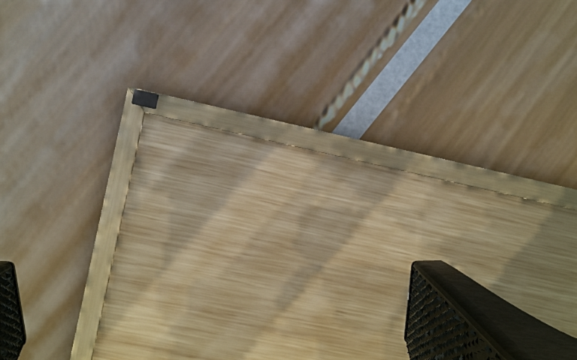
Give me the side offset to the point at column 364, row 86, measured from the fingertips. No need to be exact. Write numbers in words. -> Six centimetres to the right.
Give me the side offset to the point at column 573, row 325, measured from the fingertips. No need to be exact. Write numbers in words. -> Fifteen centimetres to the right.
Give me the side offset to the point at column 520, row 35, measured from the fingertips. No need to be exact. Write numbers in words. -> Thirteen centimetres to the right.
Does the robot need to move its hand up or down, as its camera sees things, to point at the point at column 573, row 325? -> Down.
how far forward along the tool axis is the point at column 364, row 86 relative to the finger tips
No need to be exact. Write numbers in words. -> Fifteen centimetres.
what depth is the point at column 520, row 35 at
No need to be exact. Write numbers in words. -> Twenty-seven centimetres.
